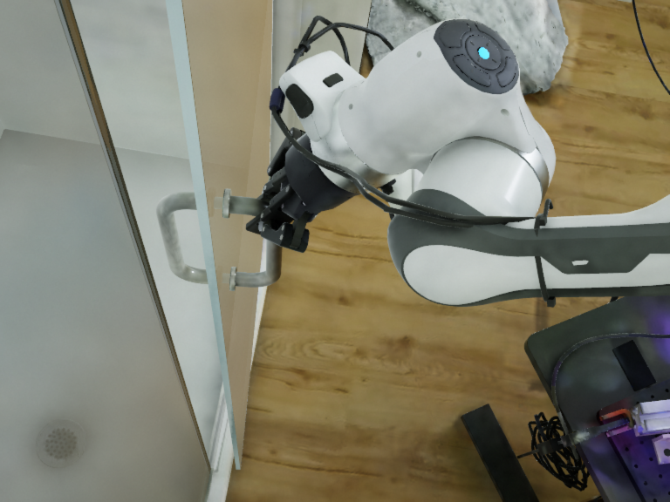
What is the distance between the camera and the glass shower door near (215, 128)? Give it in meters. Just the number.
0.73
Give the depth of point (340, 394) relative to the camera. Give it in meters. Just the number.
1.96
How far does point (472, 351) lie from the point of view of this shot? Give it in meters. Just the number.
2.03
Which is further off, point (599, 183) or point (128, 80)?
point (599, 183)
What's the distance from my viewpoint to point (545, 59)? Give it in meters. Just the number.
2.38
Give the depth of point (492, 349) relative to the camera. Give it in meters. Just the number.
2.04
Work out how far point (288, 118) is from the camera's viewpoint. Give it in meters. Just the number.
1.95
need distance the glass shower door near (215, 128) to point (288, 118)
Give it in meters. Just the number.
1.24
